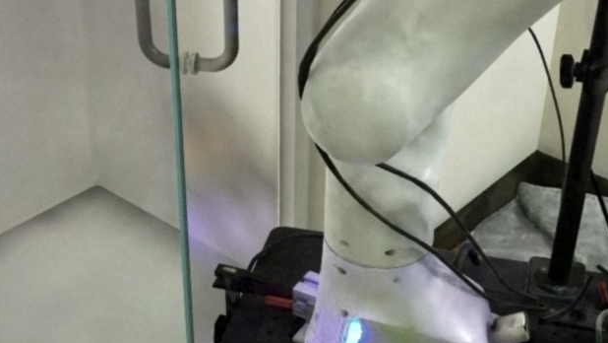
How far back from the lens is the spot at pixel (x=300, y=51)? Answer: 2.14 m
What distance is the spot at pixel (x=574, y=103) from the camera at? Answer: 2.70 m
i need the depth for the spot at pixel (x=151, y=54) Answer: 1.41 m
How far away does the spot at pixel (x=53, y=239) sit from the point where this was shot? Answer: 2.63 m
Depth reading at the spot at pixel (x=165, y=273)? Answer: 2.52 m
Guess how far the spot at pixel (x=25, y=171) is from the lens. Answer: 2.65 m
Camera-to-spot at pixel (x=594, y=106) range? Answer: 1.17 m
